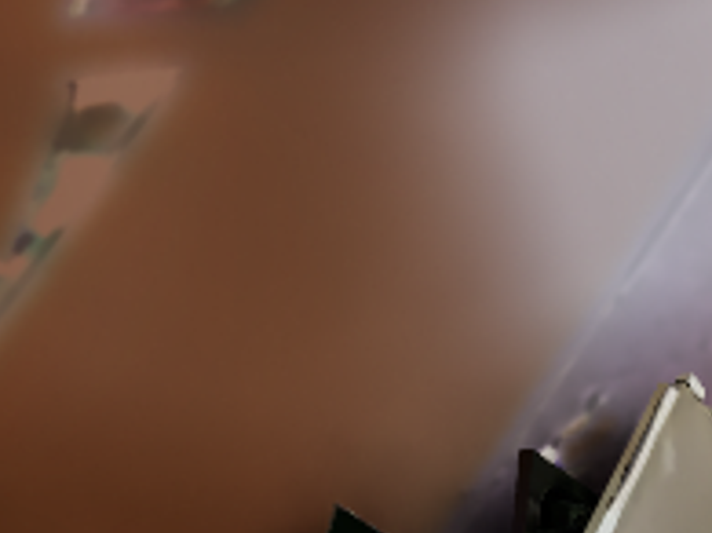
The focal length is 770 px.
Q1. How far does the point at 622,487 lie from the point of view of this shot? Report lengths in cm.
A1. 15.4 cm

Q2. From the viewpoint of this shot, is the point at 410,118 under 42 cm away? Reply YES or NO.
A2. YES

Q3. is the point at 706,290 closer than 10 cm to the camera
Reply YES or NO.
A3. NO

